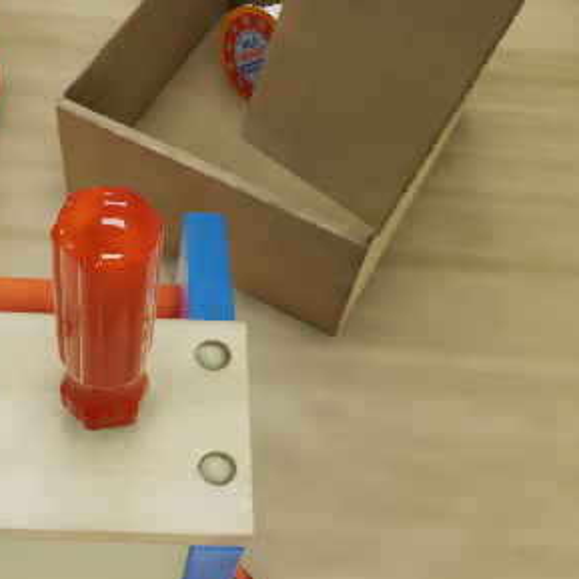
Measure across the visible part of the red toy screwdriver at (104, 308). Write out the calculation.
Real span ~ 2.4 cm
Edge pixels: (54, 308), (155, 308)
Span in the image = 155 - 54 = 101 px
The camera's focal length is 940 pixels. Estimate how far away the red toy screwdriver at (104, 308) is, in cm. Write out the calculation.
Distance from the camera = focal length * real span / span in the image = 940 * 2.4 / 101 = 22.3 cm
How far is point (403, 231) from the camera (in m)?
0.464
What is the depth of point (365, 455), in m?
0.404
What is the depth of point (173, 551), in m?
0.270
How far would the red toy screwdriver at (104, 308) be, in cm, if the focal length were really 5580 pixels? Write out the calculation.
Distance from the camera = focal length * real span / span in the image = 5580 * 2.4 / 101 = 132.6 cm
